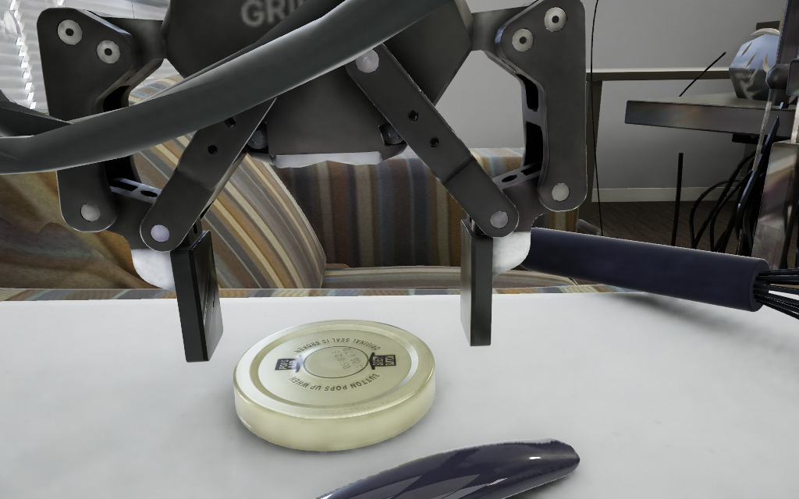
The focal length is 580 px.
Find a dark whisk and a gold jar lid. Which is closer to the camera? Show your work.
Dark whisk: pixel (690, 277), depth ≈ 23.9 cm
Gold jar lid: pixel (345, 375), depth ≈ 18.4 cm
Compare the depths: 18.4 < 23.9
Answer: gold jar lid
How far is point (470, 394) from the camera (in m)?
0.192
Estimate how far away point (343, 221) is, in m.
1.037
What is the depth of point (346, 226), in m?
1.040
